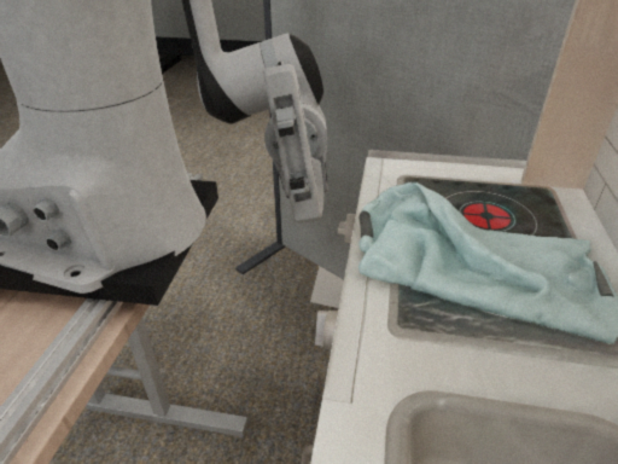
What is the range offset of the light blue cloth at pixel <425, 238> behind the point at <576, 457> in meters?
around 0.12 metres
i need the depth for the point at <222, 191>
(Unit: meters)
around 1.56 metres
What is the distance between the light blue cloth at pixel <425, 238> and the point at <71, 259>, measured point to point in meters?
around 0.32 metres
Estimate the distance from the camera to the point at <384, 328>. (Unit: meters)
around 0.39 metres
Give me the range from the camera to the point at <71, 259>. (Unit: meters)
around 0.40 metres
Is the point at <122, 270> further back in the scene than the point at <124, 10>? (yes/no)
yes
